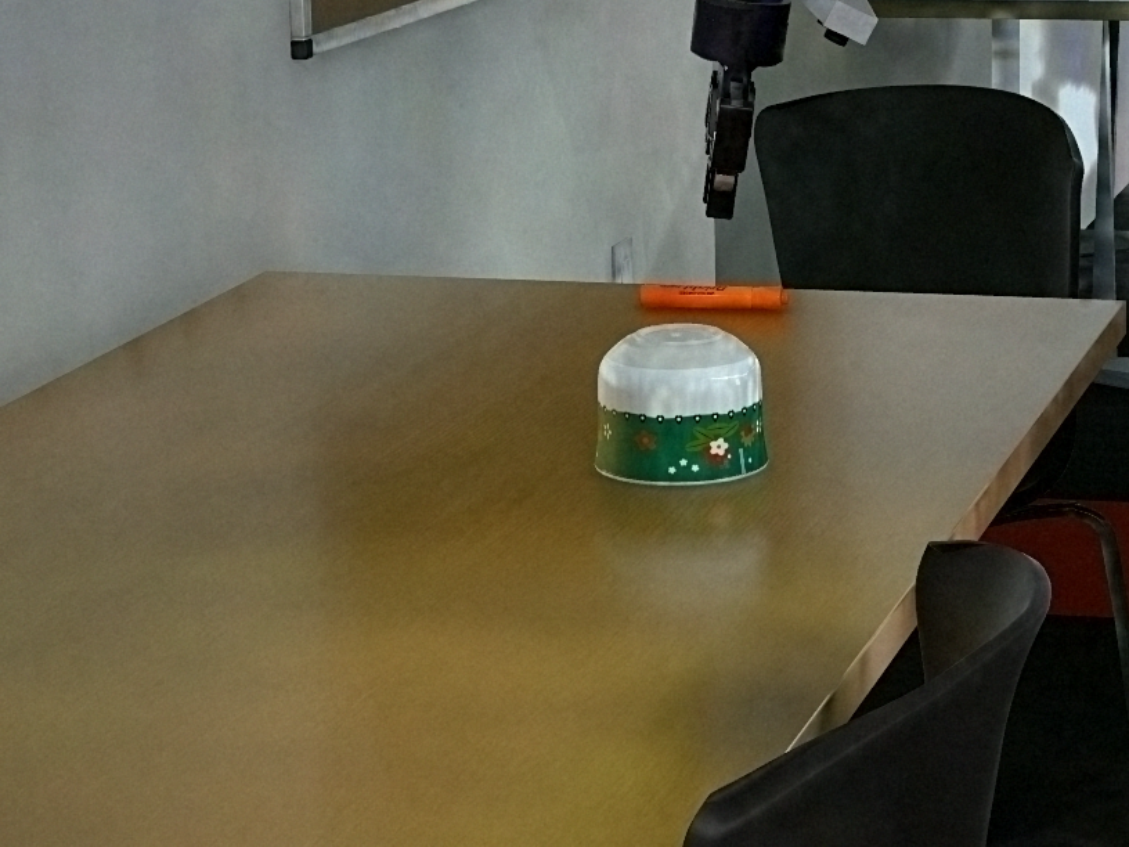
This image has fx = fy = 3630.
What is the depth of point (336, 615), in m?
2.137
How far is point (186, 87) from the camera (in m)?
2.998
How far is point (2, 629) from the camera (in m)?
2.121
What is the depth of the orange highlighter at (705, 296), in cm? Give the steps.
Physical size ≈ 9.3 cm
Edges: (639, 295), (751, 297)
Size in pixels = √((751 - 639)² + (297 - 295)²) = 112 px
Distance = focal length · physical size / size in pixels = 3630 · 9.3 / 112 = 301.4 cm
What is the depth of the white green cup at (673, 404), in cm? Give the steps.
Physical size ≈ 11.1 cm
Edges: (597, 404), (762, 404)
Size in pixels = 762 - 597 = 165 px
Distance = focal length · physical size / size in pixels = 3630 · 11.1 / 165 = 244.2 cm
